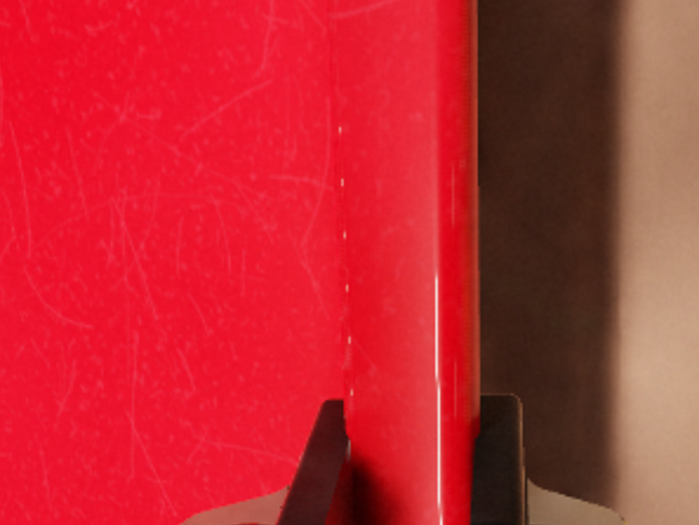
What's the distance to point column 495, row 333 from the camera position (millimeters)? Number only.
190
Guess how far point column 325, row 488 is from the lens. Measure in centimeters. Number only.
13.5
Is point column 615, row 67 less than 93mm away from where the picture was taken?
No
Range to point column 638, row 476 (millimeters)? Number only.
187
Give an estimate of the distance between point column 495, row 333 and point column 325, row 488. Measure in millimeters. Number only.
63
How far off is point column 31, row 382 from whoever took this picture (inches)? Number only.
8.2
